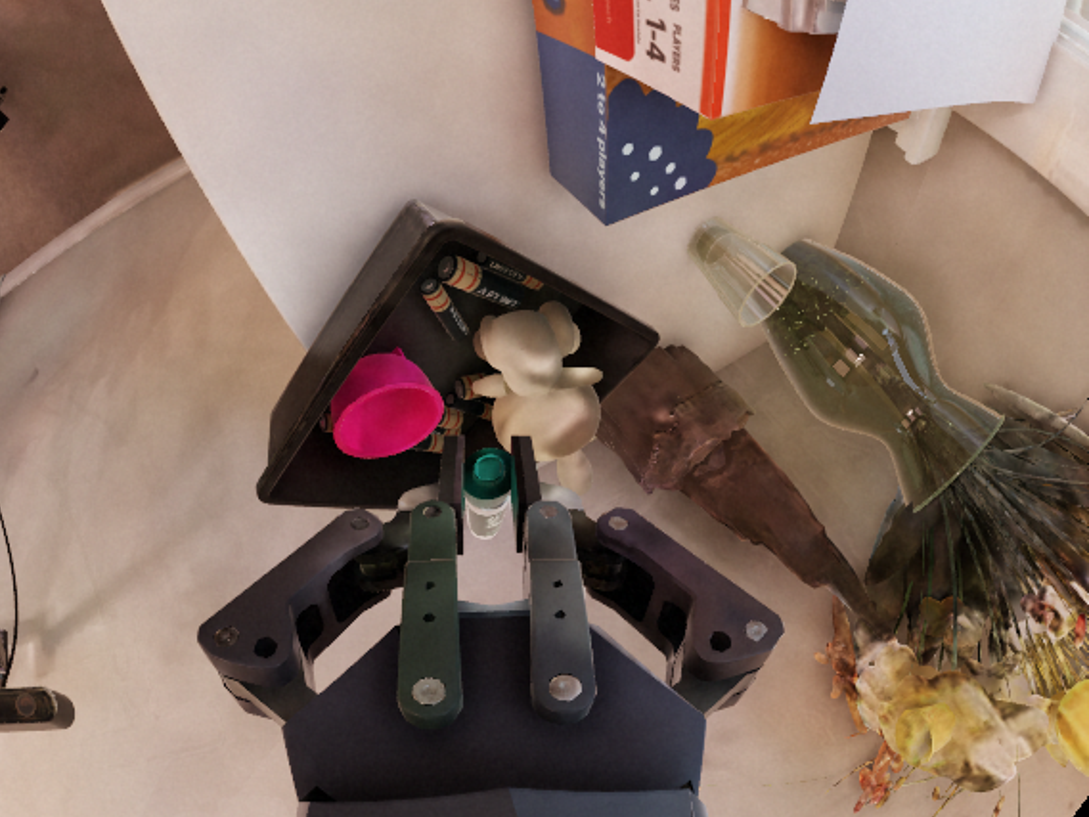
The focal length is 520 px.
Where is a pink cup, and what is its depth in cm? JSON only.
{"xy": [379, 425], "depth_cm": 28.5}
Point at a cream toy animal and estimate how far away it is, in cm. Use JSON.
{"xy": [529, 375], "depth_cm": 25.2}
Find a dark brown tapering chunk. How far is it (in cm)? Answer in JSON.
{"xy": [728, 467], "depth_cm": 34.9}
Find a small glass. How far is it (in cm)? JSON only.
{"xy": [739, 259], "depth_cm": 27.7}
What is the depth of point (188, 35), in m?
0.129
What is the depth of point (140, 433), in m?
0.574
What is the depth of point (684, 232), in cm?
30.8
